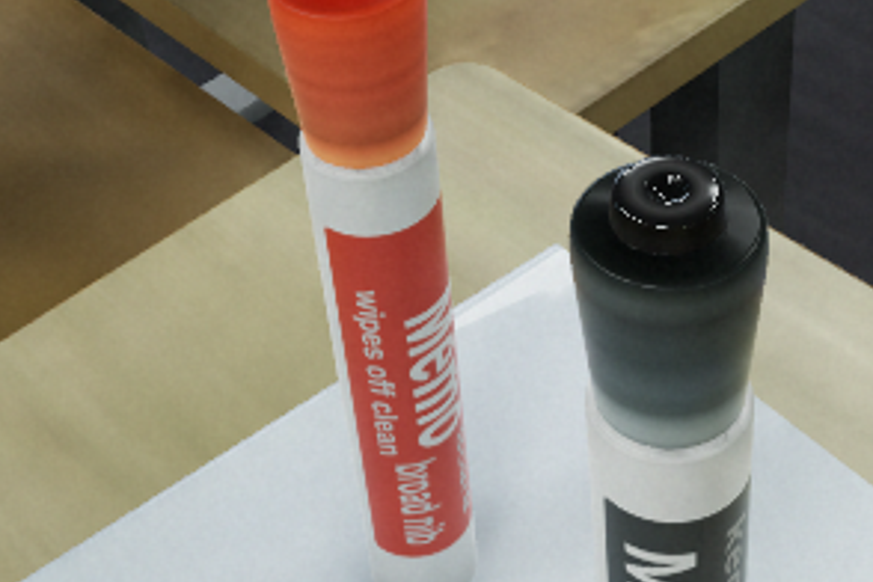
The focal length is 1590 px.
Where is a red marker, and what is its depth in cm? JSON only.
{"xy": [378, 230], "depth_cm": 20.1}
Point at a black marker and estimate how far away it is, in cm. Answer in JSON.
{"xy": [672, 571], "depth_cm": 16.9}
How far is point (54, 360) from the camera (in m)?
0.529
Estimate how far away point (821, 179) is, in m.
1.762
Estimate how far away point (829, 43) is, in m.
1.952
